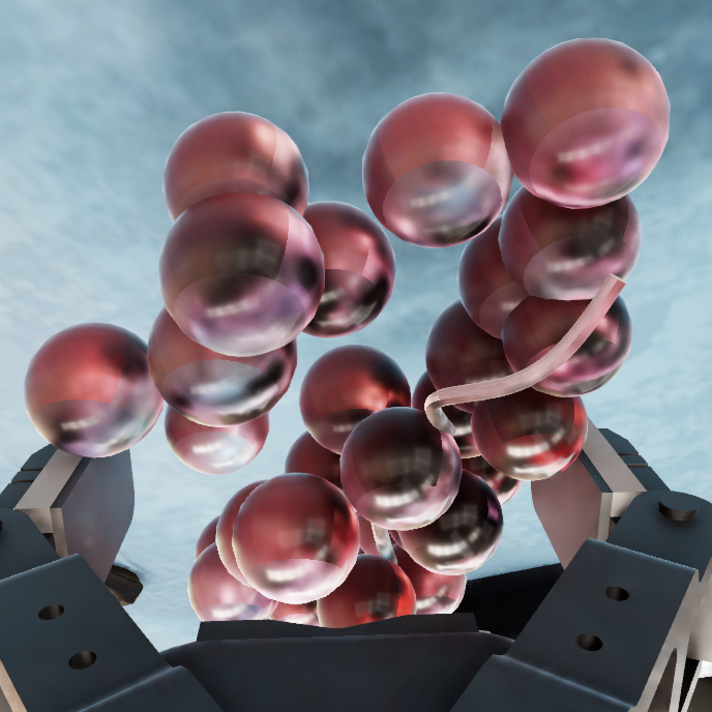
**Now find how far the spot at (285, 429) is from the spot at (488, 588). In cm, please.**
17.6

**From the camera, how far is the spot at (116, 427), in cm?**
11.4

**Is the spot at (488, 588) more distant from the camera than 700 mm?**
No.

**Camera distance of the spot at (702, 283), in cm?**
21.9

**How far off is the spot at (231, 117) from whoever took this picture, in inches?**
3.8

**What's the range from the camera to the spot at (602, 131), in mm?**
87

